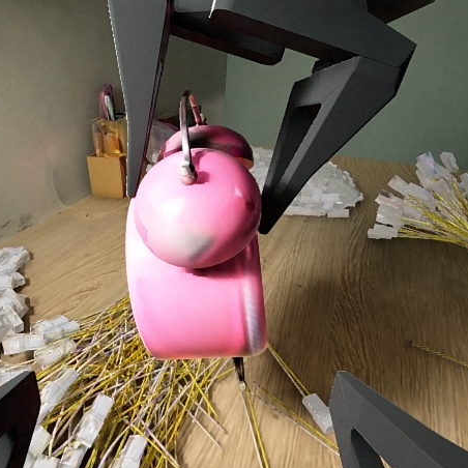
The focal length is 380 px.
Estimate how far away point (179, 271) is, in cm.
14.7
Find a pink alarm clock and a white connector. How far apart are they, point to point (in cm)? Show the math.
Pink alarm clock: at (184, 191), depth ≈ 12.9 cm
White connector: at (49, 390), depth ≈ 24.1 cm
Difference in the image plane ≈ 14.0 cm
Depth difference = 24.1 − 12.9 = 11.2 cm
Straight-line distance = √(difference in the image plane² + depth difference²) = √(14.0² + 11.2²) = 17.9 cm
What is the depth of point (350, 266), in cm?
43.7
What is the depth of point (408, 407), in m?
0.274
